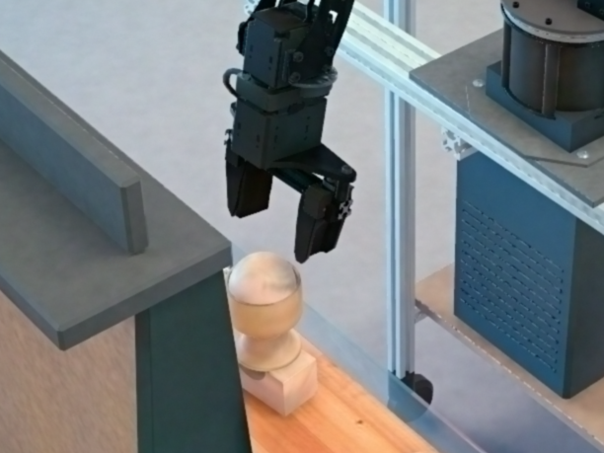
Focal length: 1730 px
Need to know the nearer one: the ball seen at (x=248, y=281) or the point at (x=52, y=226).
Answer:
the point at (x=52, y=226)
between the point at (x=483, y=397) and the point at (x=273, y=430) which is further from camera
Answer:
the point at (x=483, y=397)
Range to the arch block seen at (x=285, y=383)?
Answer:
approx. 1056 mm
Range to the point at (x=339, y=255)?
Answer:
approx. 2028 mm
Could you estimate how far the point at (x=585, y=364) is from the camera?
Answer:
approx. 1568 mm
Is the separation between the point at (x=190, y=99) and the camera under 1000 mm? (Y/N)
Answer:
N
